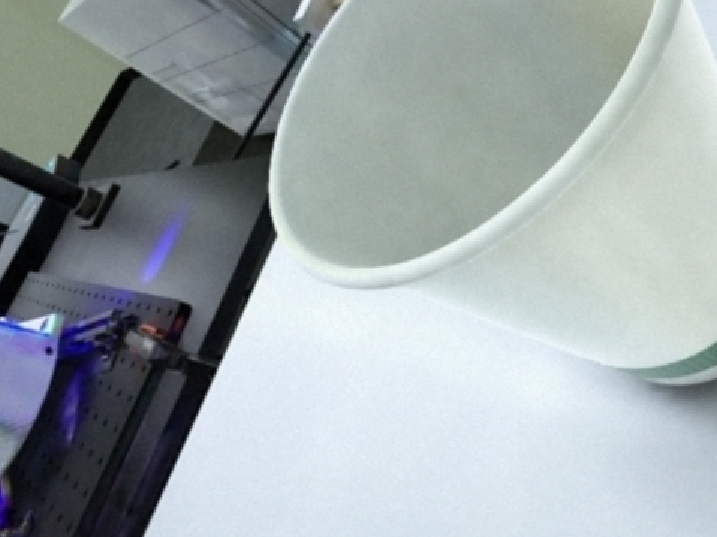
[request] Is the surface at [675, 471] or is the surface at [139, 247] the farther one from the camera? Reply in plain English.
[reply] Of the pair the surface at [675, 471] and the surface at [139, 247], the one farther out is the surface at [139, 247].
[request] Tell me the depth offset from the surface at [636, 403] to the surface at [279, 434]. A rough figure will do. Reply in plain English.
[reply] Relative to the camera, the surface at [279, 434] is deeper than the surface at [636, 403] by 11 cm.
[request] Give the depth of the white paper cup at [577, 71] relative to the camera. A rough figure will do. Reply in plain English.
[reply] The white paper cup at [577, 71] has a depth from the camera of 15 cm.
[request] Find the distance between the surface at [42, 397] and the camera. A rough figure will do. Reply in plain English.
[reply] The camera sees the surface at [42, 397] at a depth of 60 cm.
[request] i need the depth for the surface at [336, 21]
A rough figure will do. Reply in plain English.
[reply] The distance from the camera to the surface at [336, 21] is 14 cm.
